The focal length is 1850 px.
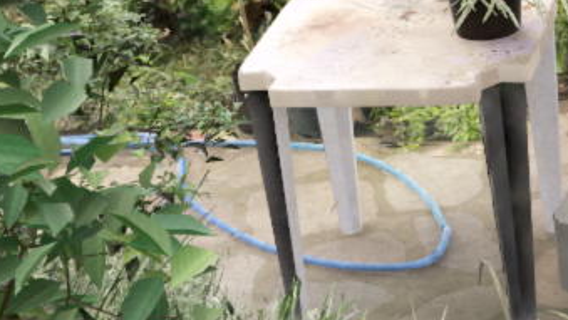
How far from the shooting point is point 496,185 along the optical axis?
4.179 meters

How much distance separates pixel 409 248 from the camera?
481.3cm

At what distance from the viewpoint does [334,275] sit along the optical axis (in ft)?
15.555

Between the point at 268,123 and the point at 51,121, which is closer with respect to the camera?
the point at 51,121

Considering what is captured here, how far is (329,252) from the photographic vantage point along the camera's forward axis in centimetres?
486.2

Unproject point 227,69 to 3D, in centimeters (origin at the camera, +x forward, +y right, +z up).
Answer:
(591.0, -18.2, 28.9)

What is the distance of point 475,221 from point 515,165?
74.1 cm

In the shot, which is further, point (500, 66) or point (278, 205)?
point (278, 205)

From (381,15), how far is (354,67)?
1.045 feet

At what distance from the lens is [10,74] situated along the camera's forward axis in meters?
3.062

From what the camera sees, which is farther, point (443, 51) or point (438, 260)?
point (438, 260)

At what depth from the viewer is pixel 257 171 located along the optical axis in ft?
17.653

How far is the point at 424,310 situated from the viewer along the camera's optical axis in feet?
14.800

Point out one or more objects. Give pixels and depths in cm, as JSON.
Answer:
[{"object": "striped grass plant", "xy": [480, 7], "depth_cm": 416.0}, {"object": "blue garden hose", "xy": [444, 238], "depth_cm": 479.2}]

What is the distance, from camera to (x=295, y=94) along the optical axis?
4120mm

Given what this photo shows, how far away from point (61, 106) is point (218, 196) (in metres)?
2.535

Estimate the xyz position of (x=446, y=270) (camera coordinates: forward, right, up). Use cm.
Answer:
(467.8, 41.2, -28.0)

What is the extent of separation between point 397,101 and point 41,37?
1.339 metres
